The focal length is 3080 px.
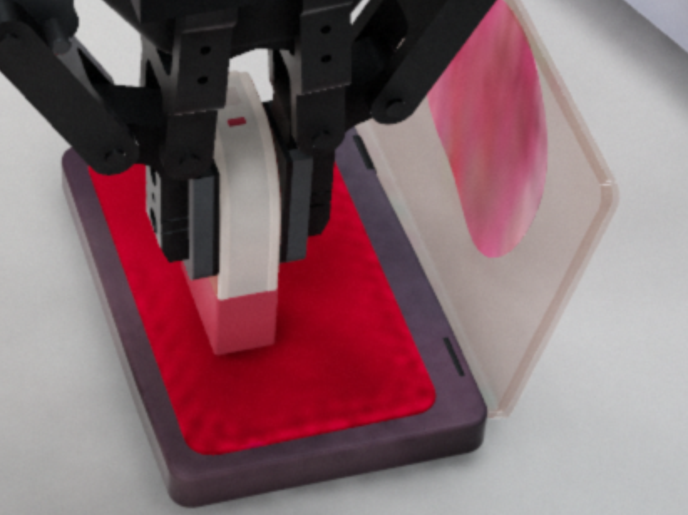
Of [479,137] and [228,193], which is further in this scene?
[479,137]

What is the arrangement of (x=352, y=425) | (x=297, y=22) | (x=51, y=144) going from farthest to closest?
(x=51, y=144), (x=352, y=425), (x=297, y=22)

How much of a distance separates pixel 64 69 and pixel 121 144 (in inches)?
1.16

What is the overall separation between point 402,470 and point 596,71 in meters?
0.163

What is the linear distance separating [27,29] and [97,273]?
5.32 inches

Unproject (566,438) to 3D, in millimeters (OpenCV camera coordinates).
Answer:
(57, 46, 783)

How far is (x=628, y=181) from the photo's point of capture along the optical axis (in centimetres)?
85.0

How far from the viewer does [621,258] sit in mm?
829

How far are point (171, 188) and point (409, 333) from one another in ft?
0.284

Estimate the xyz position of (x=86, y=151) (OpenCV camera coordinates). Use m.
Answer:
(-0.059, -0.025, 0.711)

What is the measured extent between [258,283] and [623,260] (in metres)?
0.117

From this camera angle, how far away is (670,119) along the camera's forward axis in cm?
86.9

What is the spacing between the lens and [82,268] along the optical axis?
0.818 metres

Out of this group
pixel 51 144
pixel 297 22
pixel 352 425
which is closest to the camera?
pixel 297 22

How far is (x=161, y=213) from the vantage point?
2.428ft

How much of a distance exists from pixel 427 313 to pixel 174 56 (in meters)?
0.131

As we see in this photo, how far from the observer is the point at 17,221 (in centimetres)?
82.9

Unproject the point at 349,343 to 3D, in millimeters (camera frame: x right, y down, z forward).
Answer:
(1, 22, 785)

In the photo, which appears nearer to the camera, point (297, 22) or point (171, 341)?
point (297, 22)

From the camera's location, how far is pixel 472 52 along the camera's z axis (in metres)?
0.794

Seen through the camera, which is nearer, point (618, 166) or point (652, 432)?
point (652, 432)

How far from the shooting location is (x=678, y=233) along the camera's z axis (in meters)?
0.837

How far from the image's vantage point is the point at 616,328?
0.811 m
